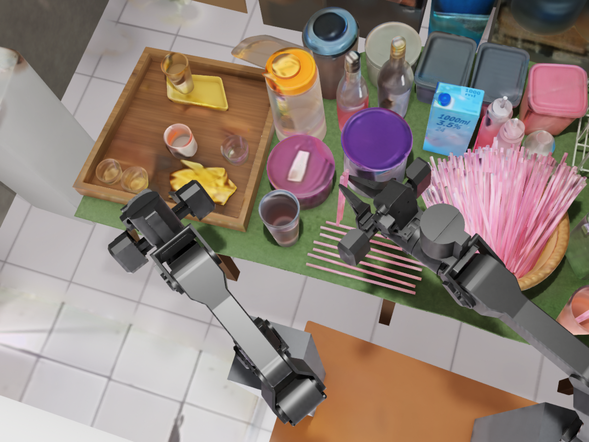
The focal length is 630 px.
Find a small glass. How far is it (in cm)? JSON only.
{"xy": [231, 151], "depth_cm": 146.4}
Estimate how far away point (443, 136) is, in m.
1.352
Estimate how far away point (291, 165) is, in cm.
134.4
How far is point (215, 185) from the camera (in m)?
1.419
